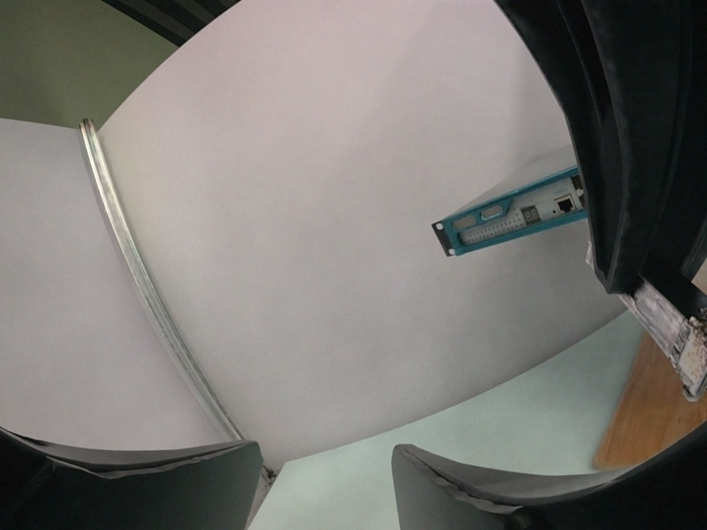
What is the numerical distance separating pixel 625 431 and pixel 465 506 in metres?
0.41

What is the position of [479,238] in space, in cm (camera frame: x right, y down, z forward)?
(12.6, -2.6, 32.1)

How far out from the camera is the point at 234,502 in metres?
0.07

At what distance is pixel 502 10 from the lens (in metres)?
0.07

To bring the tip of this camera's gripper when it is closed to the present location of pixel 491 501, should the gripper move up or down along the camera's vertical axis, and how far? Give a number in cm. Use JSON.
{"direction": "up", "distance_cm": 2.5}

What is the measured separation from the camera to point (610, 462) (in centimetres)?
24.0

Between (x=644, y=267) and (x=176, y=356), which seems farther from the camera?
(x=176, y=356)

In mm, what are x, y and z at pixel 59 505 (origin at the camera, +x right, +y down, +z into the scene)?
(-31, 25, 19)

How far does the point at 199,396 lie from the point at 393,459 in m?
0.67

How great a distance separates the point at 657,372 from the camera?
0.973ft

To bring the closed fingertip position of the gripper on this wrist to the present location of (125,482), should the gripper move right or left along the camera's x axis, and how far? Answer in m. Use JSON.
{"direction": "left", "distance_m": 0.021}

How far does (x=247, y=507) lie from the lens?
75 millimetres

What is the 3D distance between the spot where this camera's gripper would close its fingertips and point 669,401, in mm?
422

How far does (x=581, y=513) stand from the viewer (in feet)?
0.05

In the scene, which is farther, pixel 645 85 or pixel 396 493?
pixel 396 493

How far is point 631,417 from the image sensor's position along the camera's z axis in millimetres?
273

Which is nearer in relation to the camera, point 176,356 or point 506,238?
point 506,238

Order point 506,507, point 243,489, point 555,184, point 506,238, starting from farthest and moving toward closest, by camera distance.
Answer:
point 506,238 → point 555,184 → point 243,489 → point 506,507

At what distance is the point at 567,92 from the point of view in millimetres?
64

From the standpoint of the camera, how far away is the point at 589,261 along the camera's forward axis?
0.08 metres

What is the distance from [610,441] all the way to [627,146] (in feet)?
1.32

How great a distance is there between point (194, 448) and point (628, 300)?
10.1 centimetres

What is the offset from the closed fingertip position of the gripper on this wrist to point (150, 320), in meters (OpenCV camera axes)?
(-0.408, 0.063, 0.509)

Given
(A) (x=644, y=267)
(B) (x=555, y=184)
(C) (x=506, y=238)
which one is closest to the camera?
(A) (x=644, y=267)

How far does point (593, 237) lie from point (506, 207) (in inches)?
9.15

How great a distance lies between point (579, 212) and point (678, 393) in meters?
0.28

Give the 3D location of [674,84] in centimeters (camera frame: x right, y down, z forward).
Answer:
(4.8, -2.7, 2.8)
